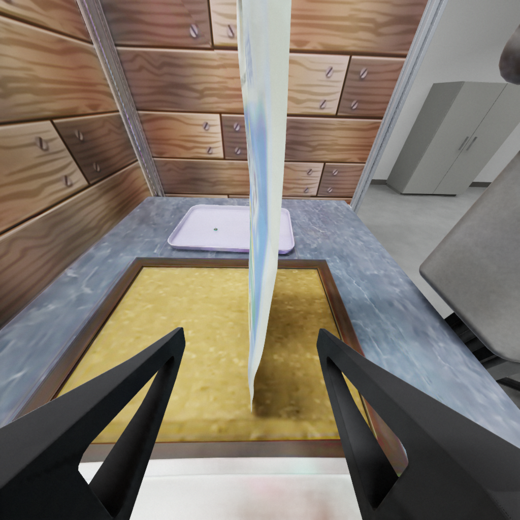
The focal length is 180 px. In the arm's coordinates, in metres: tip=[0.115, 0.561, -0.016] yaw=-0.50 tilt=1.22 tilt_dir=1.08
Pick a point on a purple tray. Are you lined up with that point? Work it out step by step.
Purple tray: at (187, 233)
Where the gripper would land if it went straight down: (252, 352)
Gap right in the image ≈ -0.179 m
Gap up in the image ≈ 0.348 m
Image right, in the arm's axes = (cos(yaw), sin(yaw)) = (cos(-0.50), sin(-0.50)) = (0.878, -0.479)
Image up, in the arm's axes = (-sin(yaw), cos(yaw)) = (0.479, 0.878)
Move = gap right · image right + gap up · image up = -0.179 · (0.878, -0.479) + 0.348 · (0.479, 0.878) = (0.010, 0.391) m
New position = tip + move = (0.115, 0.561) + (0.010, 0.391) = (0.125, 0.952) m
Distance to move = √(0.010² + 0.391²) = 0.391 m
Lined up (within 0.02 m)? 0.391 ≥ 0.02, so no
